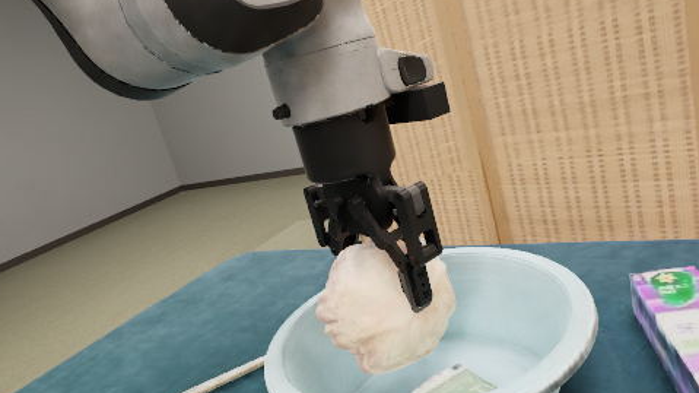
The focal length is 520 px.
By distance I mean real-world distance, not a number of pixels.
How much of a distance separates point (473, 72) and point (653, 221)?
532 millimetres

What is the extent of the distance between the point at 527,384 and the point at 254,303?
51.1 cm

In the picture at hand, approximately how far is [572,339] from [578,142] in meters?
0.953

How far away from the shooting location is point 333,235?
0.450 meters

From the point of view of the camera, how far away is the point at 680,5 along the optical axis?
969 mm

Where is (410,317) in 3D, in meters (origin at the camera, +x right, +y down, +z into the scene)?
(0.048, 0.095, 0.407)

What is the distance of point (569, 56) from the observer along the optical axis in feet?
3.702

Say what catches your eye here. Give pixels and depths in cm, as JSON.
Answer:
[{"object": "white toothbrush", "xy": [242, 370], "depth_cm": 56.6}]

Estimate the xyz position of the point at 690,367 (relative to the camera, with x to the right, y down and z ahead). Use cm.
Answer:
(22.9, 11.4, 34.5)

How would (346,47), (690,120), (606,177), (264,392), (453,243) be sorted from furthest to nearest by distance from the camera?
(453,243) → (606,177) → (690,120) → (264,392) → (346,47)

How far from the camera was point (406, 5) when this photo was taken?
4.383 feet

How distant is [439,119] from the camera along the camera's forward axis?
139.6 centimetres

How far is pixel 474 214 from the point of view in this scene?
143.5 cm

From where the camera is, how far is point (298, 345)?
45.3 centimetres

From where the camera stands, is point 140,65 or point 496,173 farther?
point 496,173

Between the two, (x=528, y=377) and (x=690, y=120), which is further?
(x=690, y=120)

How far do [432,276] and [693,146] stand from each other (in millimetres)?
885

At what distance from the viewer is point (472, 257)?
19.90 inches
